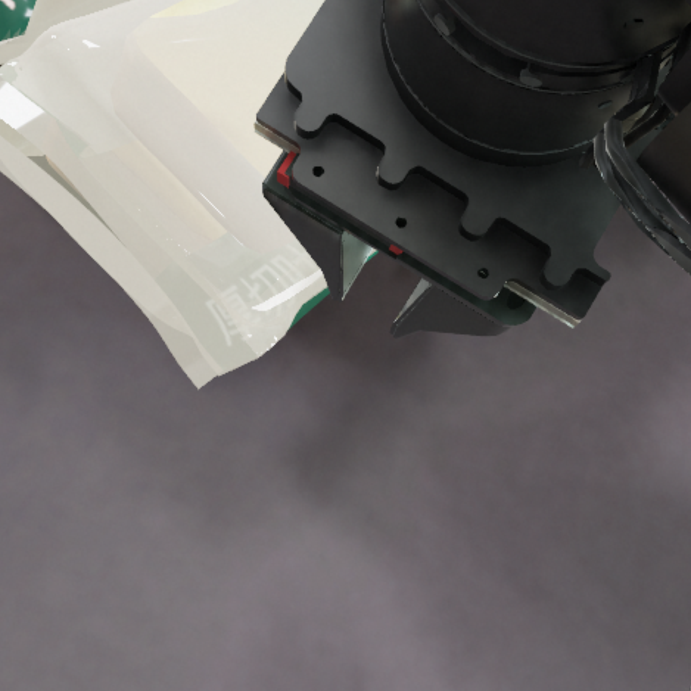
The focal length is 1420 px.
**Question:** Which sits further from the lens, pixel (335, 95) or pixel (668, 47)?
**Answer:** pixel (335, 95)

**Question:** From where this photo was taken, how far away is pixel (448, 270)? Round it.
**Answer:** roughly 12 inches

**Question:** 7 inches — is pixel (554, 153) closer than that to the camera?
**Answer:** no

**Question:** Check whether the distance from the camera to pixel (538, 86) exceeds 7 inches.
**Answer:** yes

